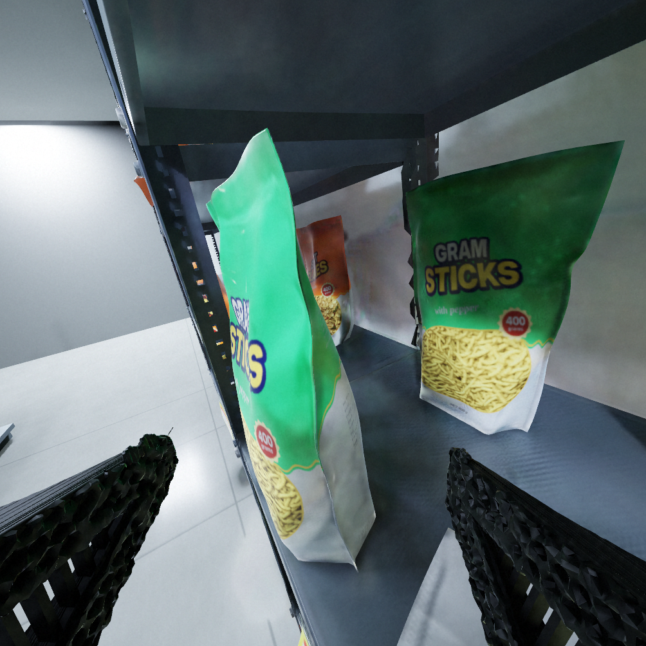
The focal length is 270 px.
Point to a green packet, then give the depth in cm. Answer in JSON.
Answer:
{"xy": [511, 257], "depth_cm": 24.9}

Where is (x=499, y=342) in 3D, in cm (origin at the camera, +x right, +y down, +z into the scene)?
(17.8, 1.9, 27.9)

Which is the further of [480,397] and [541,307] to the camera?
[480,397]

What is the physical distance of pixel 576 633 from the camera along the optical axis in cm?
4.5

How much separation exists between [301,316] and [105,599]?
4.16 inches

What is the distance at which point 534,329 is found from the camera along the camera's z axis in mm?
259

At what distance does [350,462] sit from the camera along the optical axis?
0.197m

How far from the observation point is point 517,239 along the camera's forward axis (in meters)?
0.247

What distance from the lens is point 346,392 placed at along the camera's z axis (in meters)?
0.191

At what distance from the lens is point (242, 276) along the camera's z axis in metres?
0.179

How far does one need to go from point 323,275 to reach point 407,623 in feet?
1.728

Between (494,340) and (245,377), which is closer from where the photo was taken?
(245,377)

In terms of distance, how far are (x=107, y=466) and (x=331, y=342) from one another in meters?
0.125

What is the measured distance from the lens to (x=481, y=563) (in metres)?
0.072

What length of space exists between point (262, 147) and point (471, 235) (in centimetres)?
23.4

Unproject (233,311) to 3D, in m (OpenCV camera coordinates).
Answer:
(-0.078, -0.010, 0.236)

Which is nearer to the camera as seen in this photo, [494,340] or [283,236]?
[283,236]

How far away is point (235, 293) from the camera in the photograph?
0.686 feet
